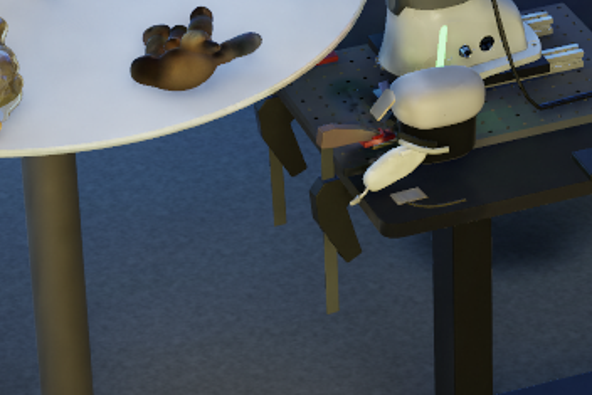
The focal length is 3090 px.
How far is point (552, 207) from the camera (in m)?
5.659
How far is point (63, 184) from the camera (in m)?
4.335
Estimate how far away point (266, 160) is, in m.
5.839
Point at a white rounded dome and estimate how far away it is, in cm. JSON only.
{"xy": [446, 89], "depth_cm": 405.3}
